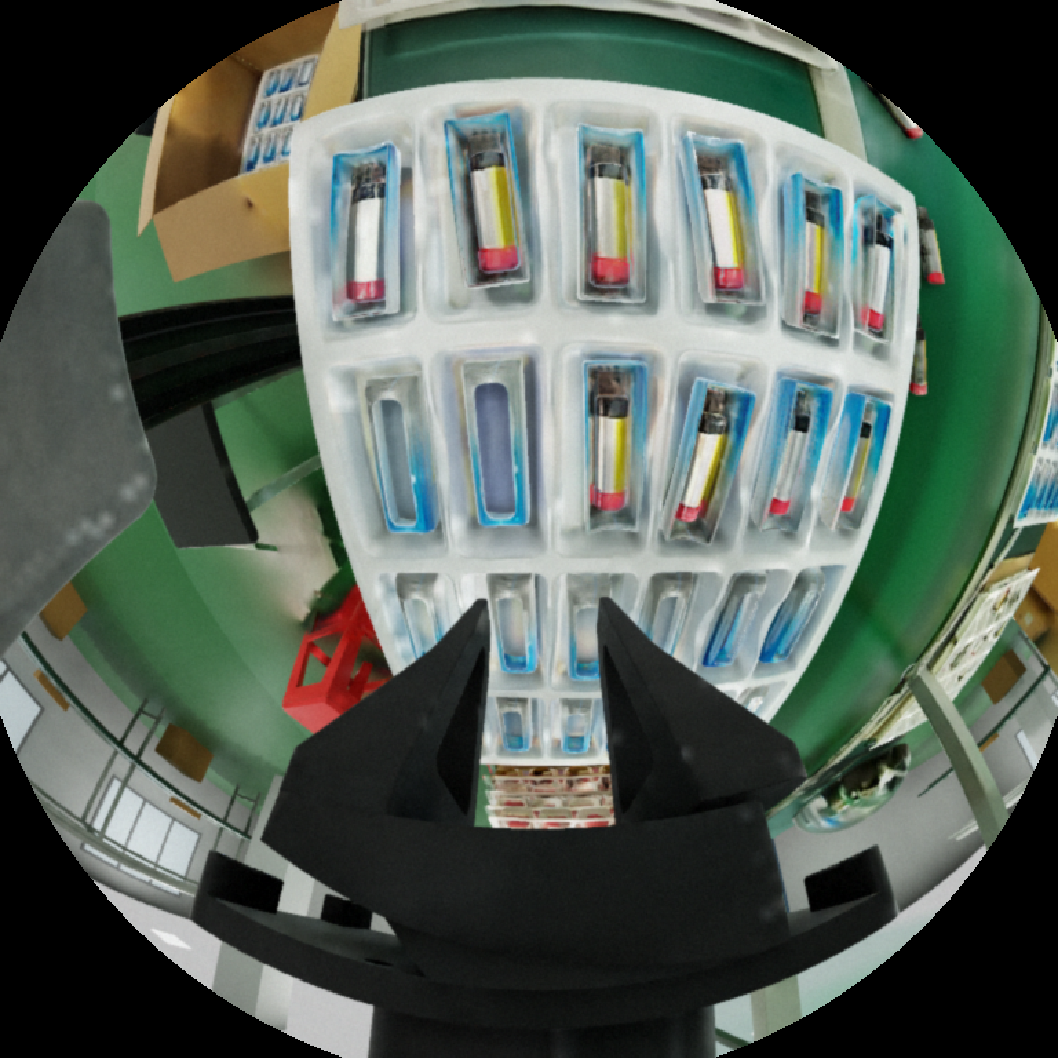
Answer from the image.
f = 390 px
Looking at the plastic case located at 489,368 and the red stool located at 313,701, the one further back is the red stool.
